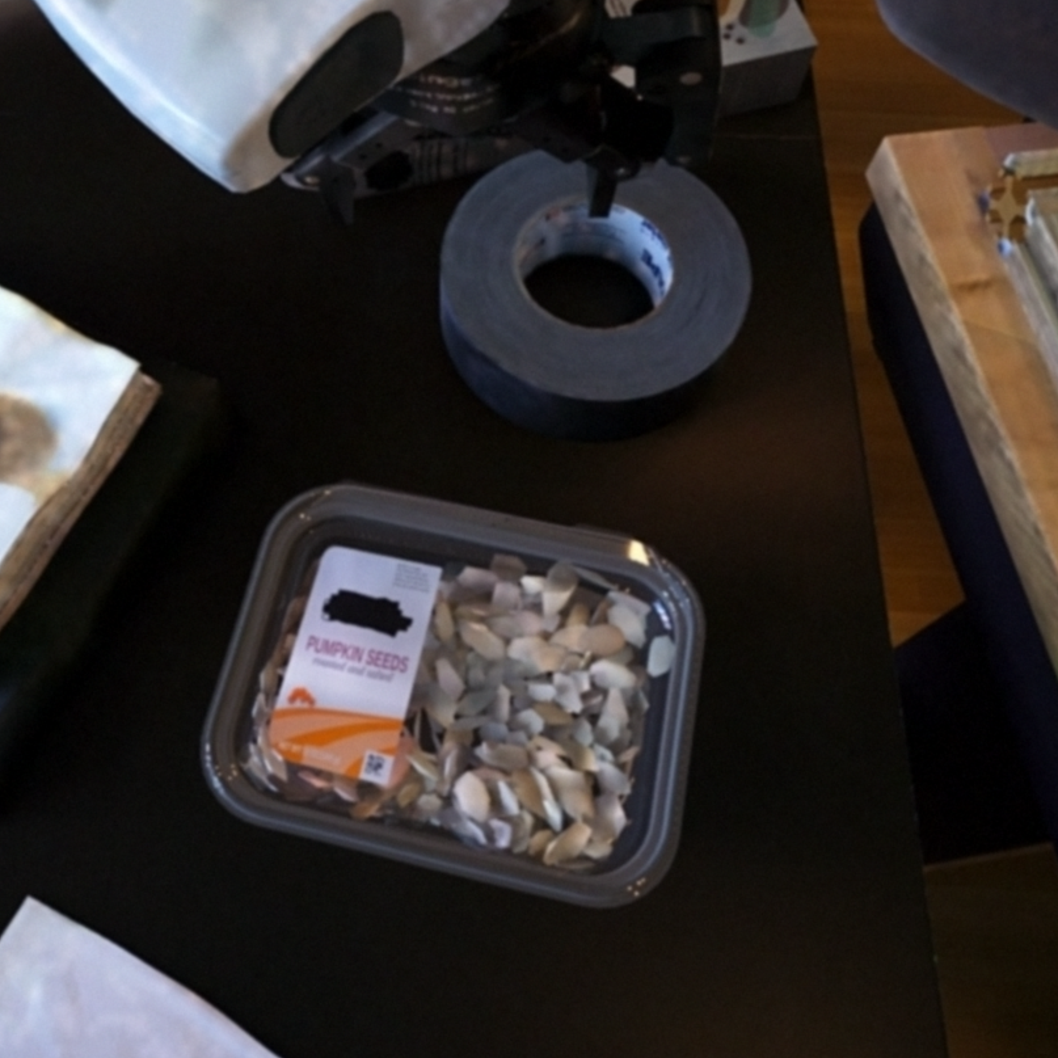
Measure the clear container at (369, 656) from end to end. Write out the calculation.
Actual size: about 17.2 cm
Endpoints: (250, 628), (672, 726)
Size in pixels = sqrt((672 - 250)^2 + (726 - 628)^2) = 433 px
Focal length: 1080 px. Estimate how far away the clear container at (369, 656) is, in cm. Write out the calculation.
Distance = focal length * actual size / size in pixels = 1080 * 17.2 / 433 = 42.9 cm
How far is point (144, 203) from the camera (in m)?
0.621
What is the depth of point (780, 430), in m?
0.552
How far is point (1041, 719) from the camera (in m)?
0.505
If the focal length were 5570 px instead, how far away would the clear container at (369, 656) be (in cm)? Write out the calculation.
Distance = focal length * actual size / size in pixels = 5570 * 17.2 / 433 = 221.3 cm
